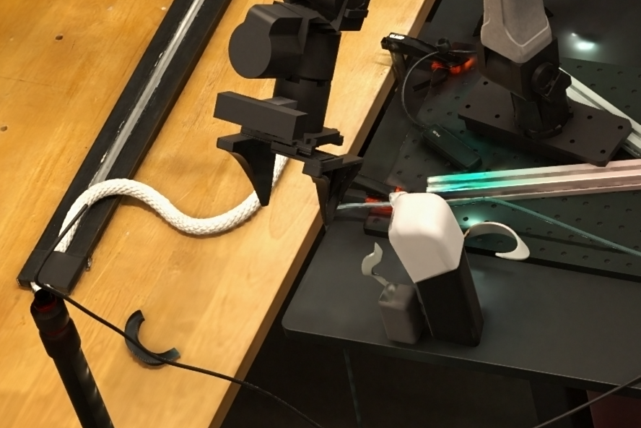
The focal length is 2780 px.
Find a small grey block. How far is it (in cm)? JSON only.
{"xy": [398, 303], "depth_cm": 302.2}
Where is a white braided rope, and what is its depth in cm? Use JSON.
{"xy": [233, 220], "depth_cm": 324.4}
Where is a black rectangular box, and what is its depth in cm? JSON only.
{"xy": [475, 160], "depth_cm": 319.6}
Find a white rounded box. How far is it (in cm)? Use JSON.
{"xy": [427, 225], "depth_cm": 290.7}
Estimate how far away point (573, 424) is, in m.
3.58
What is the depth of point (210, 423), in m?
3.07
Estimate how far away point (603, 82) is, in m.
3.25
